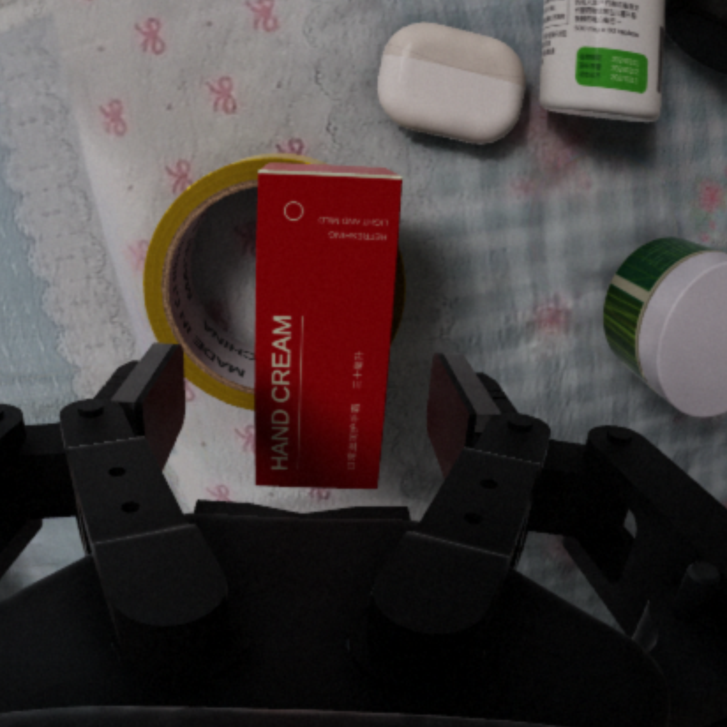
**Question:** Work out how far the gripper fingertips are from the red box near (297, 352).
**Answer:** ~1.1 inches

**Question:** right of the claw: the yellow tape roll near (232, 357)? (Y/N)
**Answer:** N

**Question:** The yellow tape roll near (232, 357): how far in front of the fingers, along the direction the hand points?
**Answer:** ~3.4 inches

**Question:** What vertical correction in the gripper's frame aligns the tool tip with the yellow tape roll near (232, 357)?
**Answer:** 1.0 inches down

